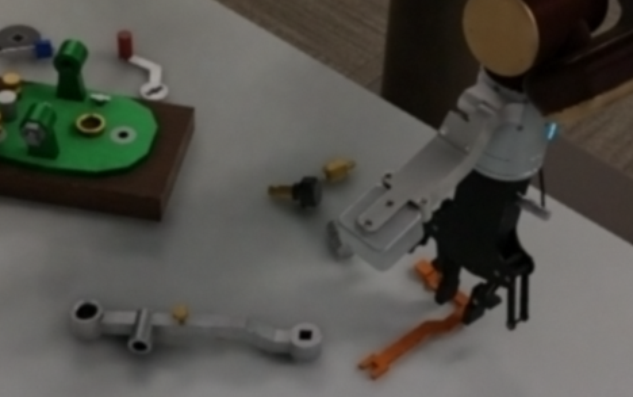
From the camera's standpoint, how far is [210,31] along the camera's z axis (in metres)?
1.30

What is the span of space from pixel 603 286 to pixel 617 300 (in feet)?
0.05

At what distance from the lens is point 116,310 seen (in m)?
1.03

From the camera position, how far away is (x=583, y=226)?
1.13 metres

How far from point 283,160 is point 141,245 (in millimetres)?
156

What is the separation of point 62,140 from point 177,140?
9.3 cm

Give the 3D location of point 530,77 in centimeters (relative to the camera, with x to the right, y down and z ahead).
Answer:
(13.4, -7.5, 85.8)

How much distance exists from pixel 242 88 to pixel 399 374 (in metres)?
0.35

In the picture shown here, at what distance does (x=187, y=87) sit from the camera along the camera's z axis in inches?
48.62

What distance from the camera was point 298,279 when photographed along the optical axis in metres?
1.07

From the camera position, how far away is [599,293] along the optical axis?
1.08 m

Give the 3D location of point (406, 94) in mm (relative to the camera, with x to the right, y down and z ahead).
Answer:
(106, -122, 1617)

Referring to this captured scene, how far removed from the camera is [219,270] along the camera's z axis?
1.07 meters

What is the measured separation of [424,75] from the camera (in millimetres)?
1584
